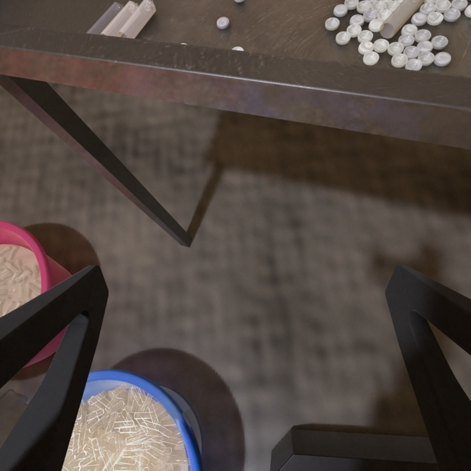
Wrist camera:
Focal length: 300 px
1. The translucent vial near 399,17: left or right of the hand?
Right.
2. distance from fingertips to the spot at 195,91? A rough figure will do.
Roughly 0.22 meters.
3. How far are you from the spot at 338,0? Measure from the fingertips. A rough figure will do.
Roughly 0.32 meters.
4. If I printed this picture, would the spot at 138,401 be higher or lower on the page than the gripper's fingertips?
Lower.
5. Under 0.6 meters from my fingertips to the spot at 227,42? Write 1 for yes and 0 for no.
1
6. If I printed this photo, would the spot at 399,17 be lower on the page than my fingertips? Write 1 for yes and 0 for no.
0.
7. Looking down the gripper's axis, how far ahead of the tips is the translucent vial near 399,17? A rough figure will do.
Roughly 0.25 meters.
